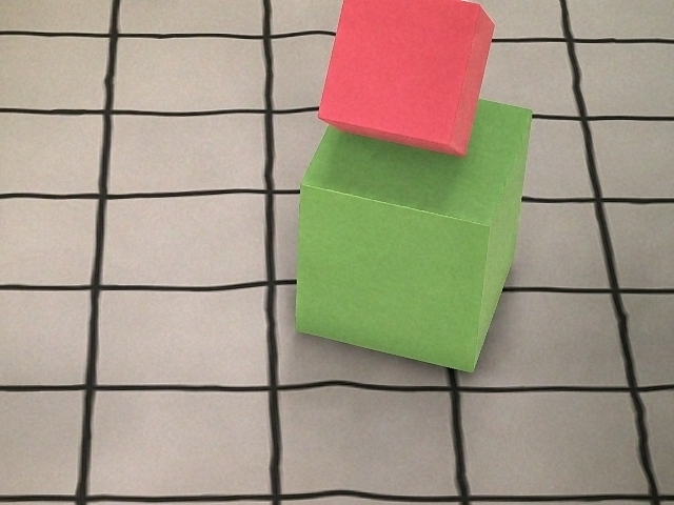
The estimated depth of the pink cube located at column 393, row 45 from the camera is 0.53 m.
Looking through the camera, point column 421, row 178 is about 0.55 m away.
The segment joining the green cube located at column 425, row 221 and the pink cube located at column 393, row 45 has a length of 0.05 m.
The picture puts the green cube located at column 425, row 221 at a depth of 0.55 m.
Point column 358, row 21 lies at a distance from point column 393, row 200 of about 0.05 m.
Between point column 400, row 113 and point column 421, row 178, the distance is 0.03 m.
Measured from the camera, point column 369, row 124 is 0.53 m away.
